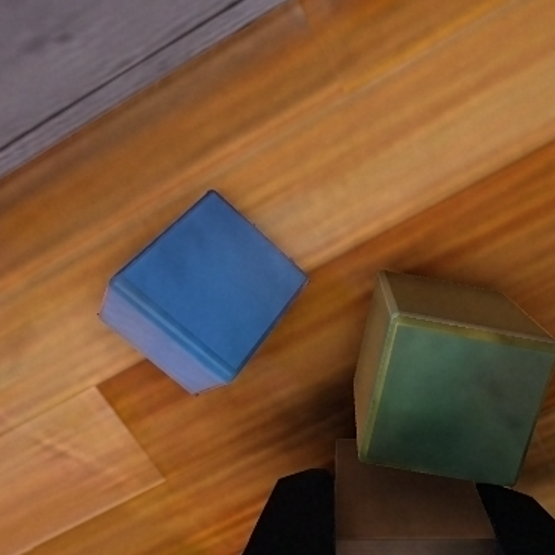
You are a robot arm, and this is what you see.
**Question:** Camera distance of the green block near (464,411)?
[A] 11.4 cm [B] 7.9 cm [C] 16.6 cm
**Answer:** [B] 7.9 cm

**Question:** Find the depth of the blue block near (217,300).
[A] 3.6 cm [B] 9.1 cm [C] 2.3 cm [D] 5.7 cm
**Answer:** [B] 9.1 cm

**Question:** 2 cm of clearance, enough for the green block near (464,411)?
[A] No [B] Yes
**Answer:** [A] No

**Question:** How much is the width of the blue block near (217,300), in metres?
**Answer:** 0.029 m.

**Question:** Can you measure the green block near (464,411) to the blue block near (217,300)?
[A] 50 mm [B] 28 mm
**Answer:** [A] 50 mm

